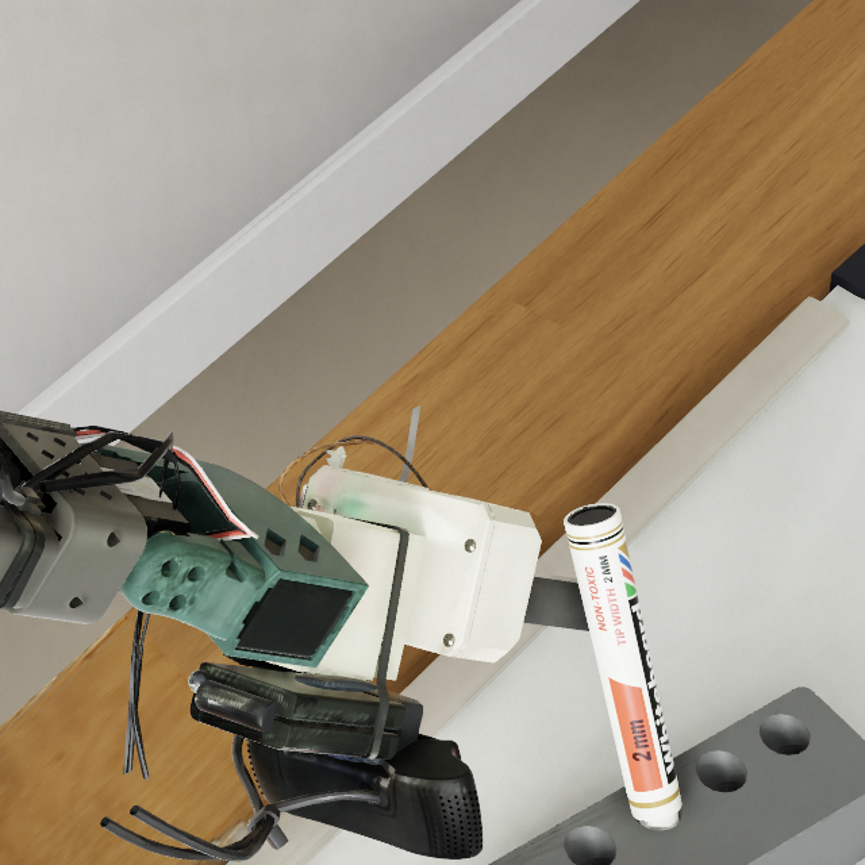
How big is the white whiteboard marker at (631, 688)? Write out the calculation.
True size ≈ 10.8 cm
Edges: (589, 505), (664, 829)
Size in the image = √((664 - 589)² + (829 - 505)²) = 333 px
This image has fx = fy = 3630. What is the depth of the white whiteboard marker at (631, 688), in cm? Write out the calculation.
Distance from the camera = focal length × true size / size in the image = 3630 × 10.8 / 333 = 117.7 cm
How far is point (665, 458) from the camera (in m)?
1.286
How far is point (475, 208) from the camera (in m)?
2.515
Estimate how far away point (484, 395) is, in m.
1.320
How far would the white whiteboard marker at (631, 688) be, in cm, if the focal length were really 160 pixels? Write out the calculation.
Distance from the camera = focal length × true size / size in the image = 160 × 10.8 / 333 = 5.2 cm
